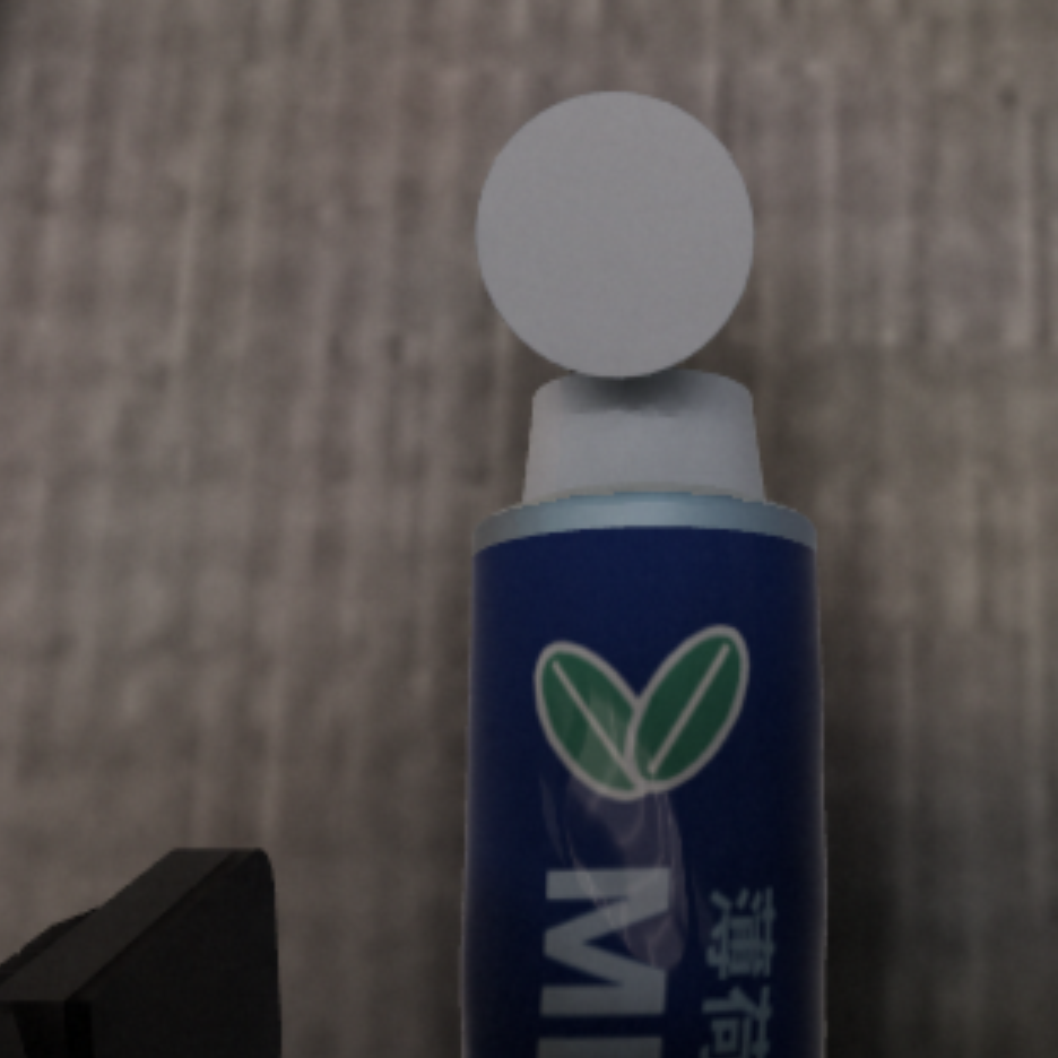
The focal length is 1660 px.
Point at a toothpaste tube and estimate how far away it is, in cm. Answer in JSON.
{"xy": [642, 954], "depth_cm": 15.2}
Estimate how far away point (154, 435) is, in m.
0.201
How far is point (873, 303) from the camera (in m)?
0.205
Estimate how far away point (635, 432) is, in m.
0.167
